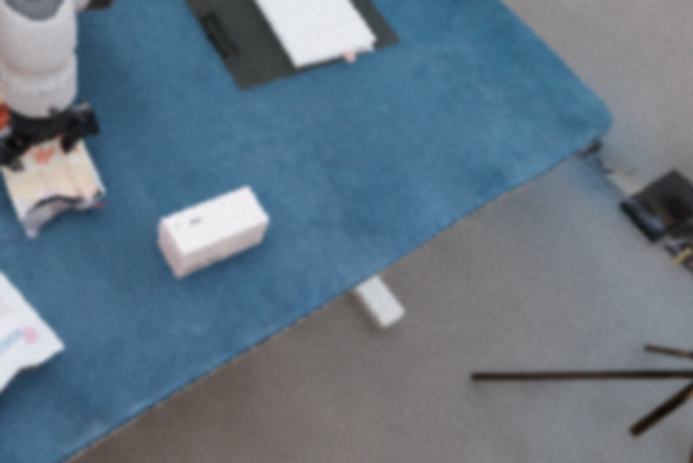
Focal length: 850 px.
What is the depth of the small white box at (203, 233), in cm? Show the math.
Physical size ~ 13.7 cm
Opposite edges: (164, 251), (260, 209)
Size in pixels = sqrt((260 - 164)**2 + (251 - 209)**2) = 105 px
Depth = focal length * physical size / size in pixels = 850 * 13.7 / 105 = 110.9 cm
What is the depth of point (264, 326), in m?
1.101
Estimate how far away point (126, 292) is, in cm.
108.9
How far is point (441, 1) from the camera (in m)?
1.555
